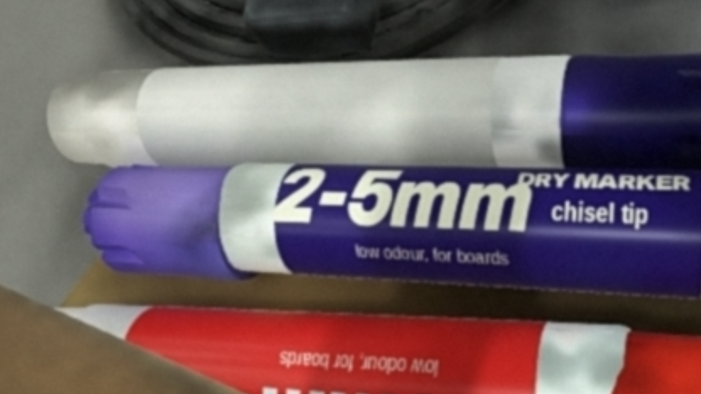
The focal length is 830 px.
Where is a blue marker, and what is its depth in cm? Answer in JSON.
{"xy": [543, 207], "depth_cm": 11.8}
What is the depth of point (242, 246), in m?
0.133
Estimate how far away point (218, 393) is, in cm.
6.8
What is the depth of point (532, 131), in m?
0.126
